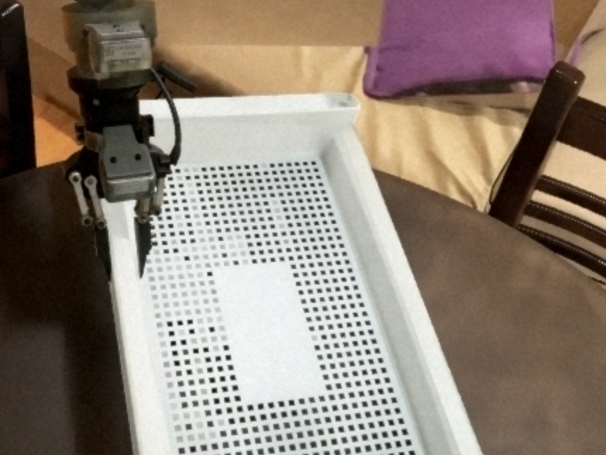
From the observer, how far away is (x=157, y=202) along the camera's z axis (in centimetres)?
70.6

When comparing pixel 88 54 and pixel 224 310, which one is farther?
pixel 224 310

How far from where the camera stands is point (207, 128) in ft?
2.853

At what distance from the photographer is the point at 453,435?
727 millimetres

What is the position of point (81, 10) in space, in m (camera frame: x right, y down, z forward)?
(-0.178, -0.173, 0.622)

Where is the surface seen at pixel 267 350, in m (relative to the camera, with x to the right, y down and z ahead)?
(-0.037, 0.120, 0.780)

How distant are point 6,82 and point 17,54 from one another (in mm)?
34

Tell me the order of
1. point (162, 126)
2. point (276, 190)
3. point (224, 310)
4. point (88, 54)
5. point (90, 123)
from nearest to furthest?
point (88, 54) → point (90, 123) → point (224, 310) → point (162, 126) → point (276, 190)

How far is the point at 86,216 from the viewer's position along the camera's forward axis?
0.693m

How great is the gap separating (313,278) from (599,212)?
0.389m

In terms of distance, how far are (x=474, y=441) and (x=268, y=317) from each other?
22.4 cm

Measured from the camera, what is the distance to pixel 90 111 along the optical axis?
652 millimetres

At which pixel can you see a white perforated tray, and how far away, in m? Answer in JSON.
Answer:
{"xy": [302, 133], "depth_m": 0.918}

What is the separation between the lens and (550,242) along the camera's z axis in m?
1.062

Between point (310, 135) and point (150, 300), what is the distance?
279 mm

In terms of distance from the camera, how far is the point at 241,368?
76.2 cm

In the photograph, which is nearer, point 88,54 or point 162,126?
point 88,54

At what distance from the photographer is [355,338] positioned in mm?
813
